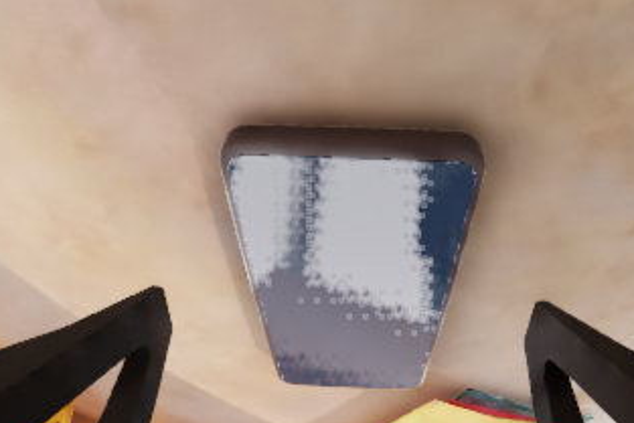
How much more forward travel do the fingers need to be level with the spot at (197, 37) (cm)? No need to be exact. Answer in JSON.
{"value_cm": 4}
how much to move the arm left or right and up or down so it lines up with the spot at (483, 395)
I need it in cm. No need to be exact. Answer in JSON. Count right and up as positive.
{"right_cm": 8, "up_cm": -16}
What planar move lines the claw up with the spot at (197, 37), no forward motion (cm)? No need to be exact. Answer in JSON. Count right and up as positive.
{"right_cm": -4, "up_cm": 6}
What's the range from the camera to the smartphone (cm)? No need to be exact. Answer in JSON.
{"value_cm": 15}
